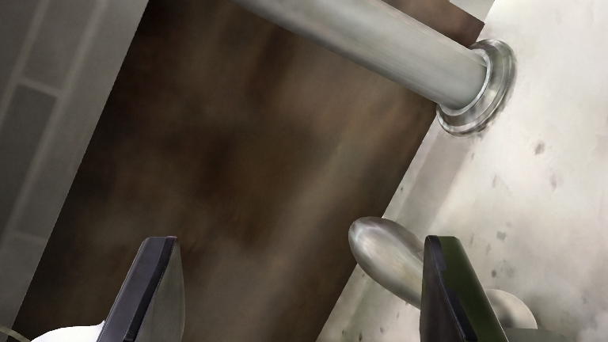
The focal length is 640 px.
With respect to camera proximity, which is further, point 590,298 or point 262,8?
point 262,8

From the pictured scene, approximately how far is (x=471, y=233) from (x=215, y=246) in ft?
0.373

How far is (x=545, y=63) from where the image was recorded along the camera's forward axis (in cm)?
26.0

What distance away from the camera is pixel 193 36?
257mm

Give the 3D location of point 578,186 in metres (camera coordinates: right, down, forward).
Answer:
(0.097, 0.005, 0.227)

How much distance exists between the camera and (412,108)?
0.998 feet

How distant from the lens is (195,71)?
263 mm

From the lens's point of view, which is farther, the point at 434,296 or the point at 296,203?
the point at 296,203

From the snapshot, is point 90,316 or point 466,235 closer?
point 466,235

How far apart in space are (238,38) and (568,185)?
13.9 cm

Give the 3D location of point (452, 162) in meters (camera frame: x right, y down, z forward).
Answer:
(0.067, -0.004, 0.289)

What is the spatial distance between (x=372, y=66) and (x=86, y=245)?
142 millimetres

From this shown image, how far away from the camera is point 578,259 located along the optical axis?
21.7cm

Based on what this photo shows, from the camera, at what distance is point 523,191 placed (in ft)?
0.812

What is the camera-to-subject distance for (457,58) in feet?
0.879

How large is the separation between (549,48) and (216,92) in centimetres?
13.7

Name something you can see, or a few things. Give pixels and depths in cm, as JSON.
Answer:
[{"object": "tap lever", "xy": [401, 255], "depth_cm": 20.6}]

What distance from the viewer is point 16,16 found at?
21.1 centimetres
